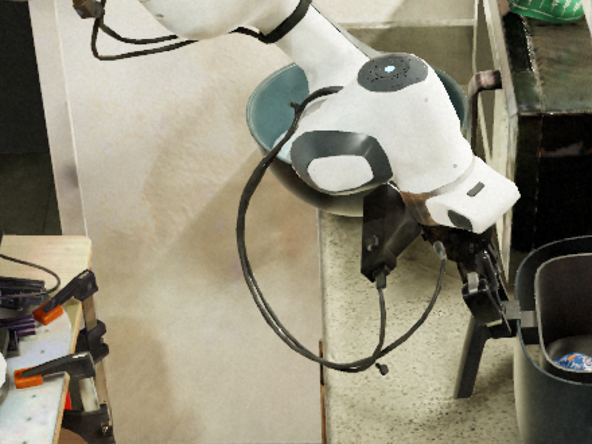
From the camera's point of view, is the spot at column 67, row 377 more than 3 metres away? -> nope
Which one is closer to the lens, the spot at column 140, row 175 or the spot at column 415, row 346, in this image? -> Going with the spot at column 415, row 346.
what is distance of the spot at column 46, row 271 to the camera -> Approximately 2.27 metres.
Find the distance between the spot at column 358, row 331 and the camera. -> Looks like 2.14 metres.
